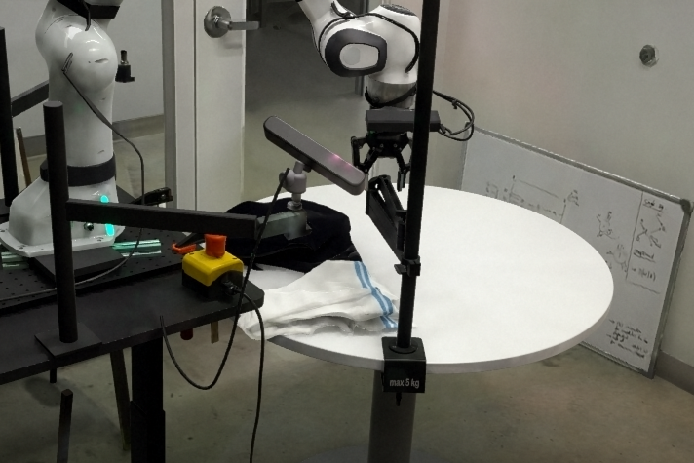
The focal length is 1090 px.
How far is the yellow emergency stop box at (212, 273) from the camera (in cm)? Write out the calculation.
True span ≈ 10.4 cm
Endpoints: (182, 272), (242, 275)
Span in the image = √((242 - 182)² + (275 - 272)²) = 60 px
Depth = focal length · true span / span in the image = 1090 · 10.4 / 60 = 188.9 cm
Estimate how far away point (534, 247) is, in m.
2.473
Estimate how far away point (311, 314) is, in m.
2.039
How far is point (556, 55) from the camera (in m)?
3.406
